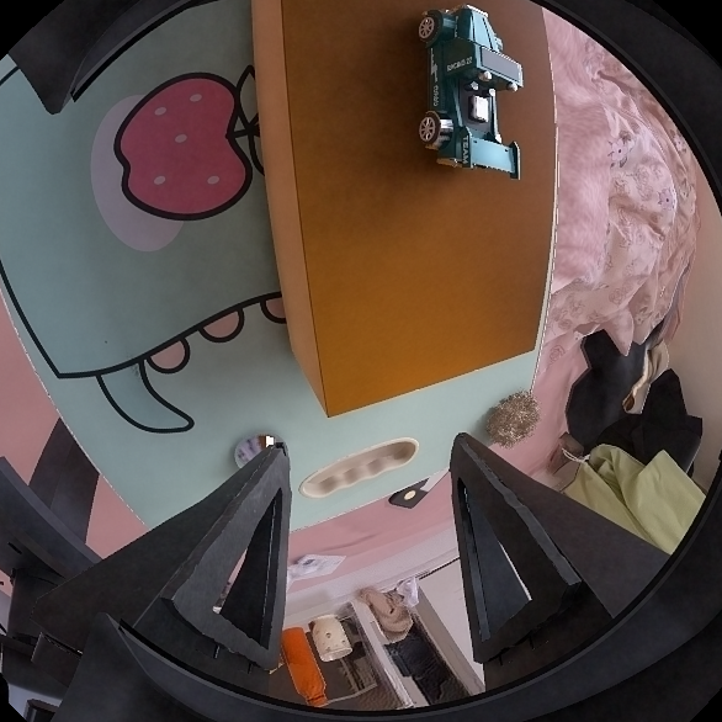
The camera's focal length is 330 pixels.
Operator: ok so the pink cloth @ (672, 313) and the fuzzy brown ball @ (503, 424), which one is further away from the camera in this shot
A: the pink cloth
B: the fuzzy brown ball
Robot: A
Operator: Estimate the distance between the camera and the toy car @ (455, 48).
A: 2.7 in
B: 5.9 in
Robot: A
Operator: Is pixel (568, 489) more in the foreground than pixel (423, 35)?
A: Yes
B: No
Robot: B
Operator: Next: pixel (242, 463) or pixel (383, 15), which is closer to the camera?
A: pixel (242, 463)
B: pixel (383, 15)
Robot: B
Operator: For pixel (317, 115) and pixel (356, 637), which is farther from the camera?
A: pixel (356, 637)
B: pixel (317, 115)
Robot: A
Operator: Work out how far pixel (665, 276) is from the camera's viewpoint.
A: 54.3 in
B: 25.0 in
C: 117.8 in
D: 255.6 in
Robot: B
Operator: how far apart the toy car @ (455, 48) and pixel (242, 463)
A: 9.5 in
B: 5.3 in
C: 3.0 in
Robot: A
